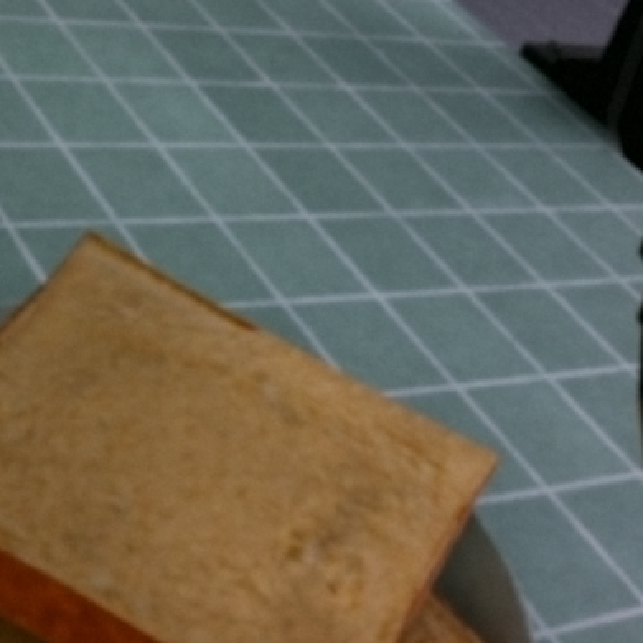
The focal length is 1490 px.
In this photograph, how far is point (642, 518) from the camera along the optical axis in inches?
17.81

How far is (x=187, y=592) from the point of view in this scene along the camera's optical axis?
0.287m

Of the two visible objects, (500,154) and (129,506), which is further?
(500,154)

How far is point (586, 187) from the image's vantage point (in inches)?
24.99

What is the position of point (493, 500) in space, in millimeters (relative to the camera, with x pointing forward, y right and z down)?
(435, 49, 51)

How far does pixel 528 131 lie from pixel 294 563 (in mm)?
394

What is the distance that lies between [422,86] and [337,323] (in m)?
0.215

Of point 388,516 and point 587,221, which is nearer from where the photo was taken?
point 388,516

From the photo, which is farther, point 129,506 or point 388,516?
point 388,516

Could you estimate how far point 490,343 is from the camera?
1.656 ft

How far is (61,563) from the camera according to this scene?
280 mm

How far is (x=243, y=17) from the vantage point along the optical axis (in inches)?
26.10

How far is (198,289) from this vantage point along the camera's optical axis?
472 mm

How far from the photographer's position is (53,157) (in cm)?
50.8

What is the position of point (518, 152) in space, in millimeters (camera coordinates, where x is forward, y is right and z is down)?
(641, 84, -72)

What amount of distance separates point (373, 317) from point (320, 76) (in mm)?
179

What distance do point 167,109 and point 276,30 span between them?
0.116 meters
